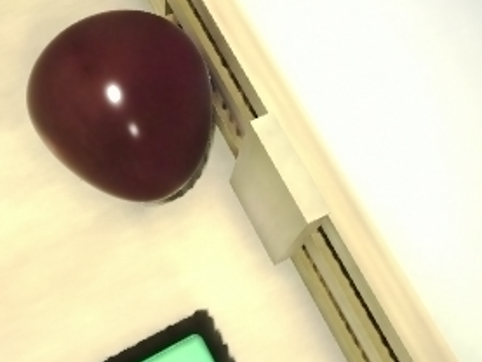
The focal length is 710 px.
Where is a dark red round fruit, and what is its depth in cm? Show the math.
Position in the image: (119, 140)
Edges: (46, 47), (205, 153)
Size in pixels = sqrt((205 - 46)^2 + (153 - 47)^2) = 191 px
True size: about 5.1 cm
Distance from the camera = focal length * true size / size in pixels = 710 * 5.1 / 191 = 19.0 cm
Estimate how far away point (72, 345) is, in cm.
20.2
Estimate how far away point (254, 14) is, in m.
0.25
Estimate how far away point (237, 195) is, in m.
0.22
